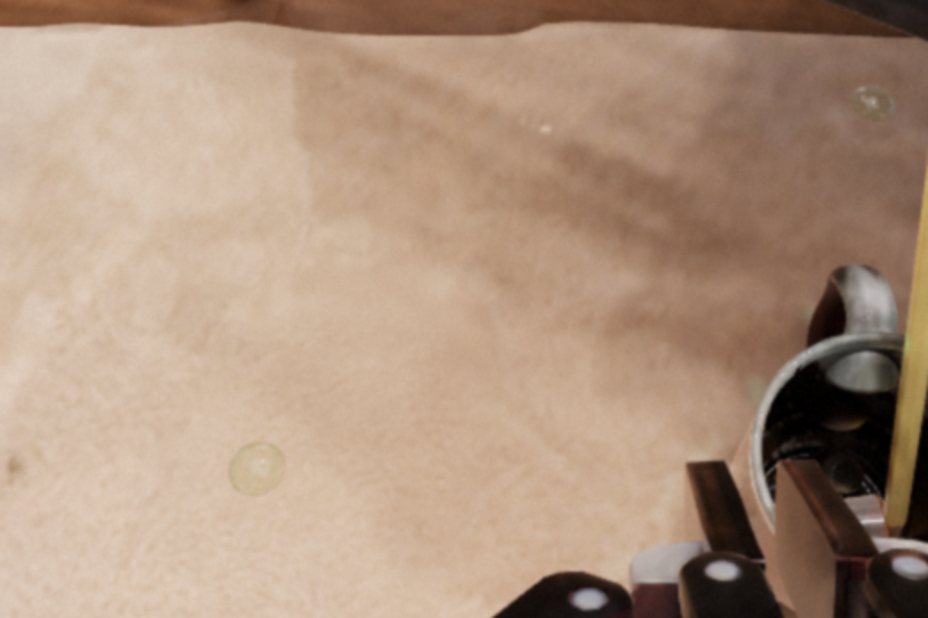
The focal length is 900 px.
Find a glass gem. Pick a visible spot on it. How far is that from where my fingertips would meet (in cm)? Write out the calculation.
Where the fingertips would meet: pixel (747, 515), depth ≈ 16.6 cm
Glass gem: pixel (268, 462), depth ≈ 32.8 cm
Forward = object depth − fingertip depth = 32.8 − 16.6 = 16.2 cm
Right of the fingertips ≈ -14.2 cm
Down from the fingertips ≈ 2.3 cm
Distance = √(forward² + right² + down²) = √(16.2² + (-14.2)² + 2.3²) = 21.7 cm
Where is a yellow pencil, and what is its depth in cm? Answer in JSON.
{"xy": [903, 460], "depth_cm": 27.5}
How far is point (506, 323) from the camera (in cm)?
35.5
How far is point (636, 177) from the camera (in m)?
0.383
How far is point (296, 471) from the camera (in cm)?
33.2
